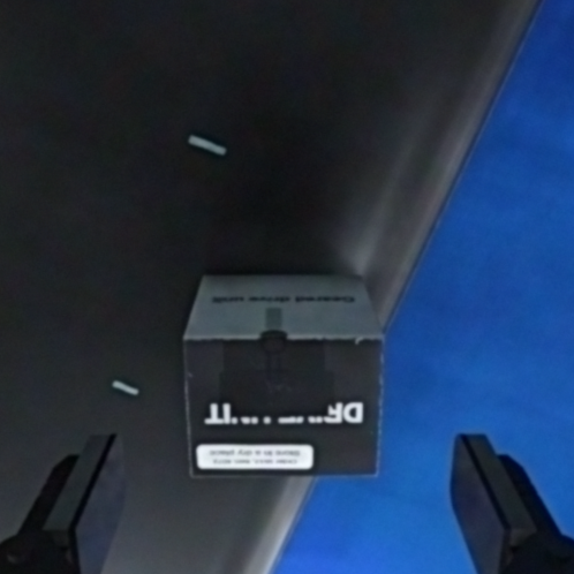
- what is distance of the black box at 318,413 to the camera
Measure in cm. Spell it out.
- Nineteen centimetres.
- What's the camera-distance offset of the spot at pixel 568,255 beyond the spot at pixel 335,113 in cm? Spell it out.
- Ten centimetres.
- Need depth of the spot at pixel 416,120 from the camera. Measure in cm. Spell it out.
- Twenty-one centimetres.
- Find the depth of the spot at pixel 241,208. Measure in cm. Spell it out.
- Twenty-two centimetres.
